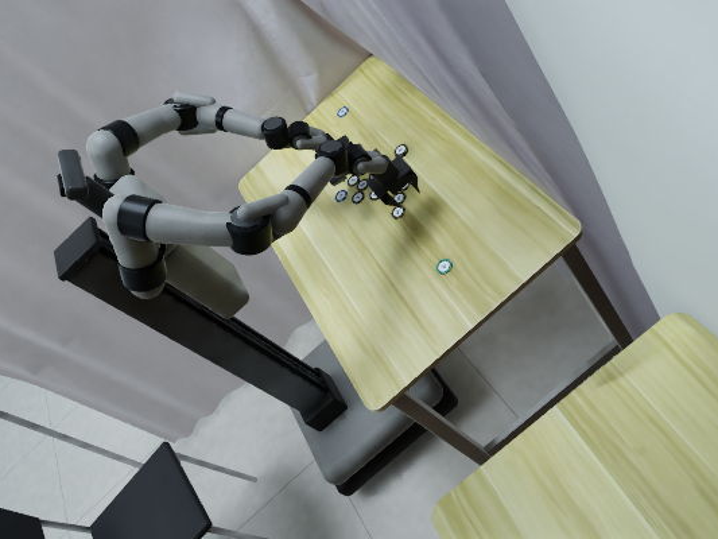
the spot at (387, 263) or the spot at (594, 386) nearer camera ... The spot at (594, 386)
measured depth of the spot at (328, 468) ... 6.9ft
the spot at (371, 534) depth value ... 7.0ft
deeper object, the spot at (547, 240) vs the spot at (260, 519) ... The spot at (260, 519)
